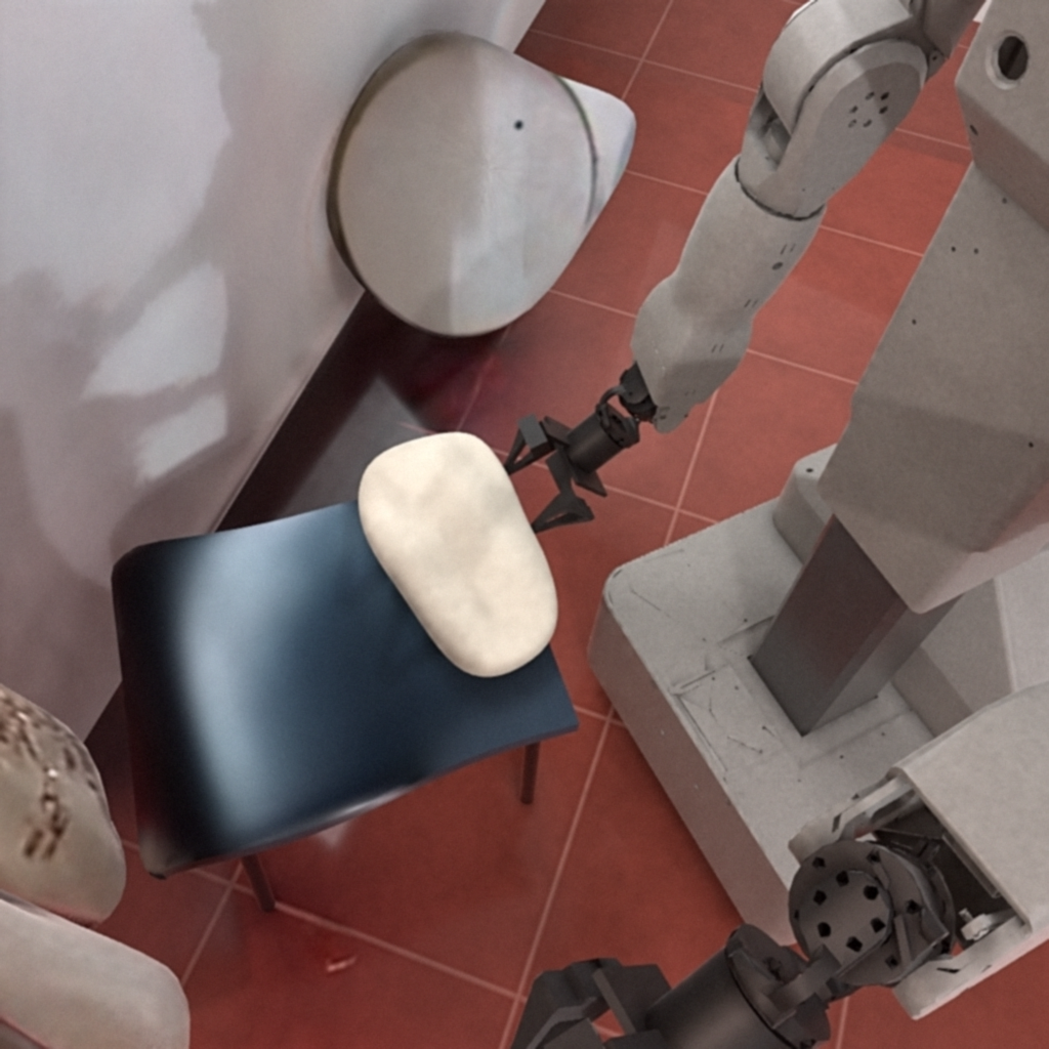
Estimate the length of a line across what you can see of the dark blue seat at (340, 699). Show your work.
Physical size ≈ 47.5 cm
Edges: (129, 744), (553, 655)
Size in pixels = sqrt((553 - 129)^2 + (744 - 655)^2) = 433 px
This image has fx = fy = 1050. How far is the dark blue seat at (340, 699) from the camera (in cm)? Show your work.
Depth = focal length * physical size / size in pixels = 1050 * 47.5 / 433 = 115.2 cm
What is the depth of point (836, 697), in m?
1.210
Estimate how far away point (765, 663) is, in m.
1.314
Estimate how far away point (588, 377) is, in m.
1.924
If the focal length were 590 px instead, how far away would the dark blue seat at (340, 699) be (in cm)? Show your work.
Depth = focal length * physical size / size in pixels = 590 * 47.5 / 433 = 64.7 cm
